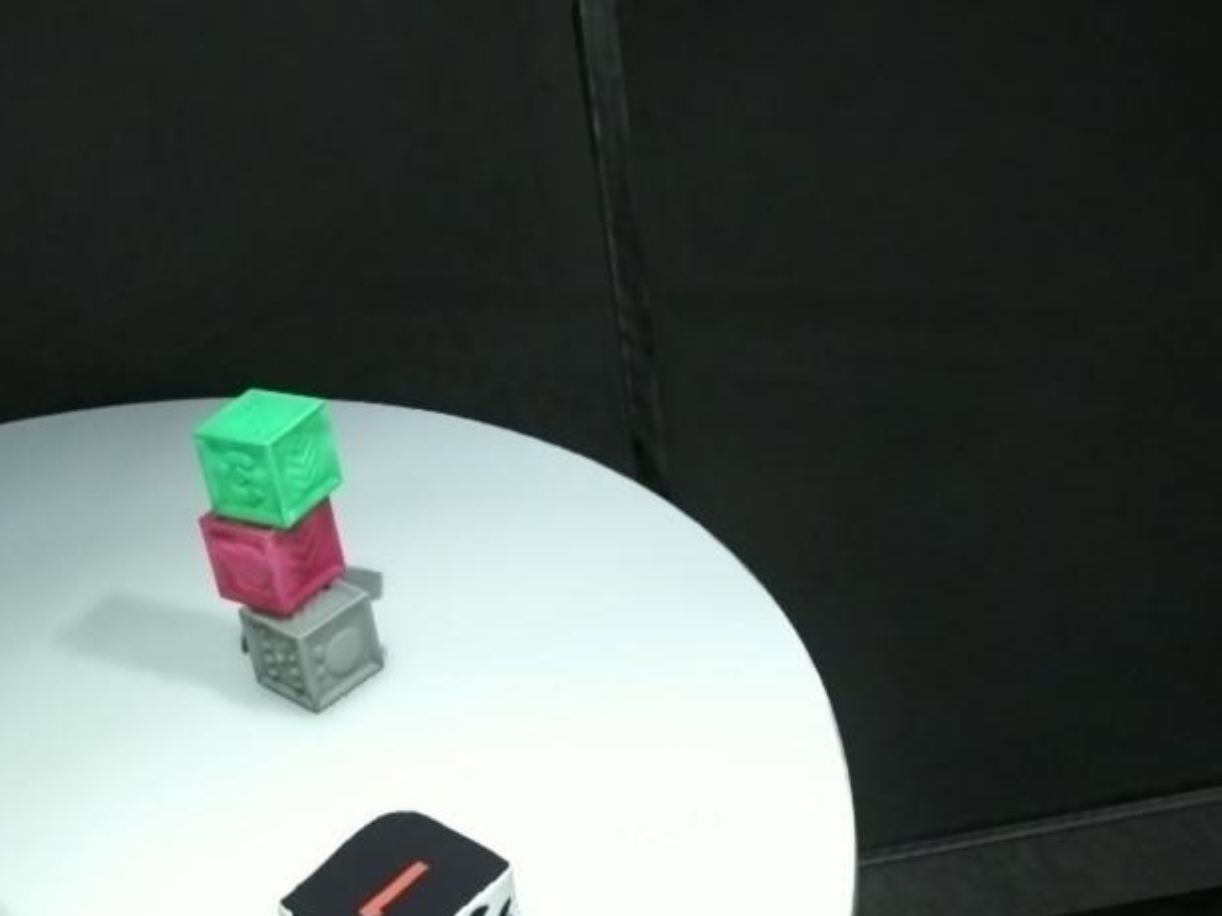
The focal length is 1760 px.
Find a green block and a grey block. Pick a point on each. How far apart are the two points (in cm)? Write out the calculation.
Green block: pixel (255, 461), depth: about 95.6 cm
Grey block: pixel (308, 660), depth: about 97.9 cm
Offset across the image: about 11.3 cm
Depth offset = 97.9 - 95.6 = 2.3 cm
Distance = sqrt(offset across the image^2 + depth offset^2) = sqrt(11.3^2 + 2.3^2) = 11.5 cm
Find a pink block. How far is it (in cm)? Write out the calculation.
Pixel: (237, 565)
Edges: (212, 566), (341, 551)
Apparent size = sqrt((341 - 212)^2 + (566 - 551)^2) = 130 px
Physical size: about 7.4 cm
Distance from the camera = focal length * physical size / apparent size = 1760 * 7.4 / 130 = 100.2 cm
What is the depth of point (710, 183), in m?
1.460
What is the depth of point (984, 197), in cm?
149.5
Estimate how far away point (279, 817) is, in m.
0.924
